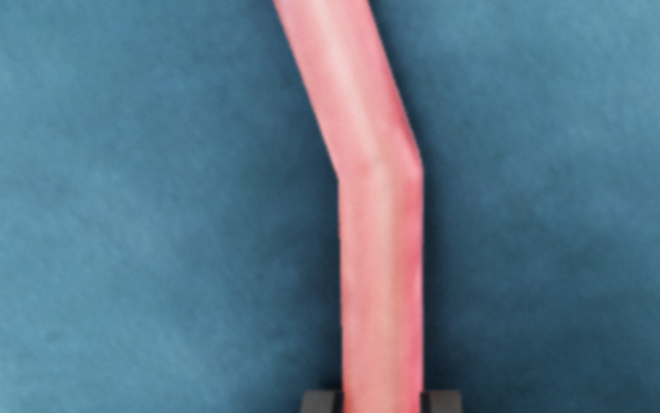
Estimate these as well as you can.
How far into the scene is point column 316, row 345, counting from the camera? No need to be exact.

About 8 inches

From the camera, how far is point column 44, row 137? No need to be exact.

About 7 inches

Along the viewing direction, how far away is point column 97, row 268? No need to be exact.

About 8 inches

From point column 316, row 345, how far is point column 44, row 137? No need to be exact.

About 2 inches

